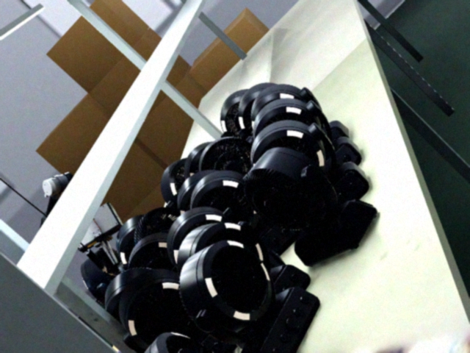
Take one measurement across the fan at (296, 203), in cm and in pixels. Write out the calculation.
Actual size ~ 28.2 cm
Edges: (251, 169), (356, 248)
Size in pixels = sqrt((356 - 251)**2 + (248 - 169)**2) = 131 px
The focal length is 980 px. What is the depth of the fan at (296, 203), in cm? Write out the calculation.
Depth = focal length * actual size / size in pixels = 980 * 28.2 / 131 = 211.0 cm
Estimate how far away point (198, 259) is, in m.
1.95
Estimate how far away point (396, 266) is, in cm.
187.5
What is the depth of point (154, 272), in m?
2.26
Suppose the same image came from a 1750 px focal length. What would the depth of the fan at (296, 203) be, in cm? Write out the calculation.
Depth = focal length * actual size / size in pixels = 1750 * 28.2 / 131 = 376.7 cm
